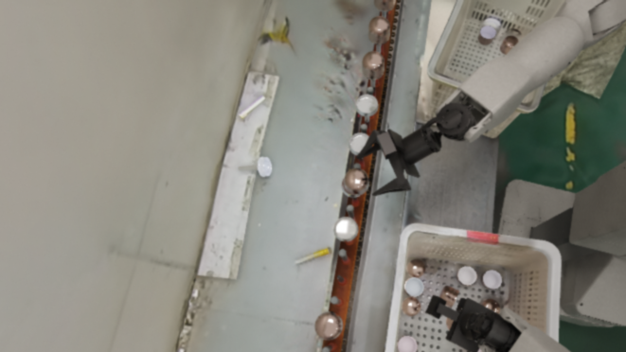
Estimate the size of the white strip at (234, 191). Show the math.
Actual span ≈ 60.0 cm
Edge pixels: (217, 277), (260, 72)
Apparent span = √((260 - 217)² + (277 - 72)²) = 209 px
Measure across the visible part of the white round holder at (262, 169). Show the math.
Actual span ≈ 8.7 cm
Edge pixels: (238, 167), (271, 167)
Apparent span = 271 - 238 = 33 px
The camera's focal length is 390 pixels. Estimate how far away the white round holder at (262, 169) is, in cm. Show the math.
Distance from the camera = focal length · actual span / apparent span = 390 · 8.7 / 33 = 102.8 cm
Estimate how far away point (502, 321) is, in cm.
71.6
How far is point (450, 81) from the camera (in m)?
1.042
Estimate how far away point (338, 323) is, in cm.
76.1
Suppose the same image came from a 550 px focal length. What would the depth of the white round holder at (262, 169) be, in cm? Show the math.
Distance from the camera = focal length · actual span / apparent span = 550 · 8.7 / 33 = 145.0 cm
